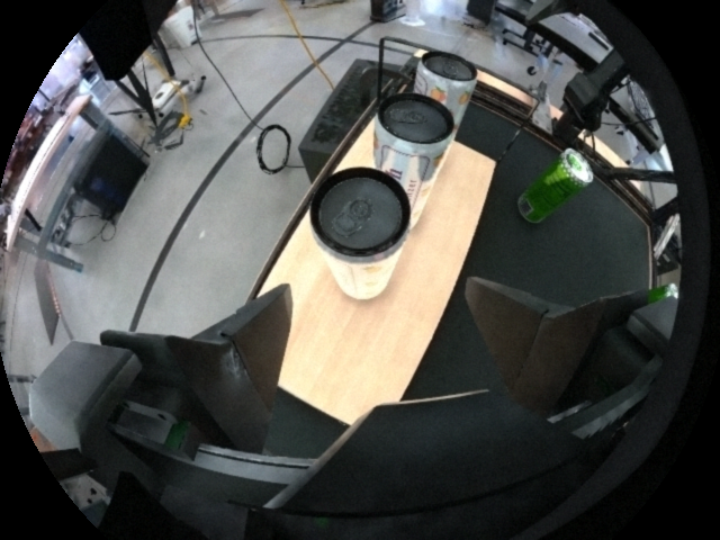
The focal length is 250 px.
Does the camera see the green can @ (555, 190) from a shorter distance than pixel (516, 178)?
=> Yes
depth from camera for pixel (485, 149)
I need it in m.
=> 0.378 metres
Say the depth of pixel (259, 210). I need it in m.
=> 1.287 metres
Could you check if pixel (246, 180) is closer to the camera than 2 metres?
=> Yes
Estimate, in the real 3D scene, the distance from pixel (510, 200) to the green can @ (555, 190). I need it in m.
=> 0.098 metres
Quick one: depth of pixel (510, 200)? I need it in m.
=> 0.352 metres
How far off is pixel (376, 345) from whoever took this picture? I need it in m.
=> 0.263 metres
